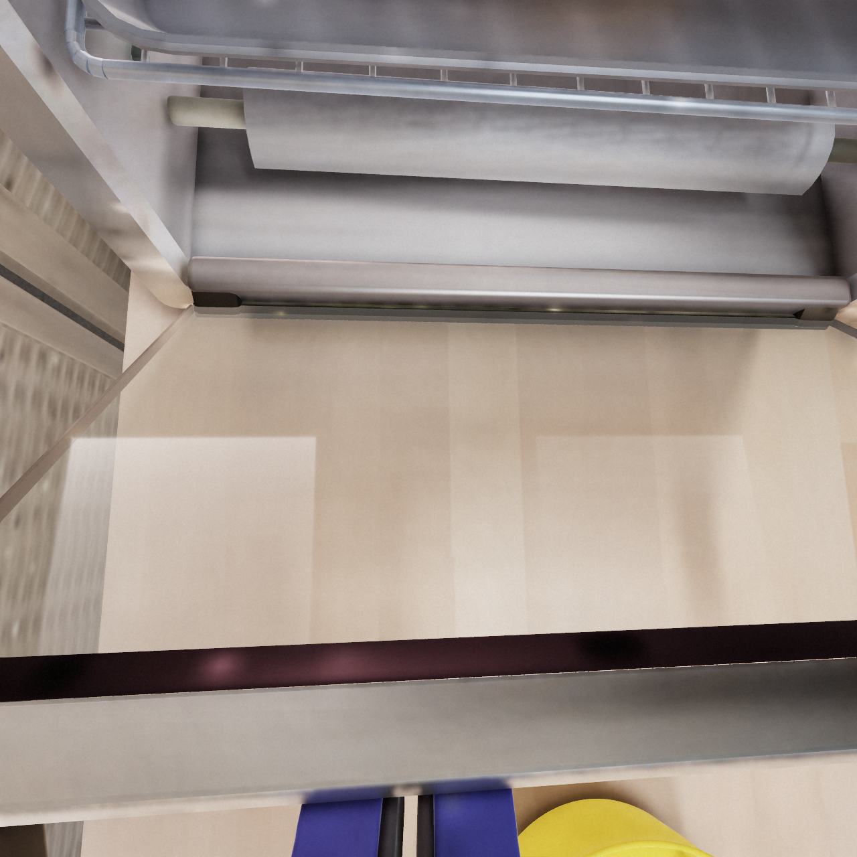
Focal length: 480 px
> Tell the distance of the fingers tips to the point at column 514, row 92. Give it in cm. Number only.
15.1
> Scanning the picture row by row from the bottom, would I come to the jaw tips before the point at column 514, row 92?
Yes
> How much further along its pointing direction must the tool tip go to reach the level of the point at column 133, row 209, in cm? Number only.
10.0
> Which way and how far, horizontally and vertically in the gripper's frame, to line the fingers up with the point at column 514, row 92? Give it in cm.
right 2.5, then up 12.6
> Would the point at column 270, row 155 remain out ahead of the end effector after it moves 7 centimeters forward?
Yes
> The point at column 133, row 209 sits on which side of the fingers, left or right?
left
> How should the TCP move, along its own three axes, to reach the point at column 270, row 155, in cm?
left 5.6, then up 12.6, then forward 13.5
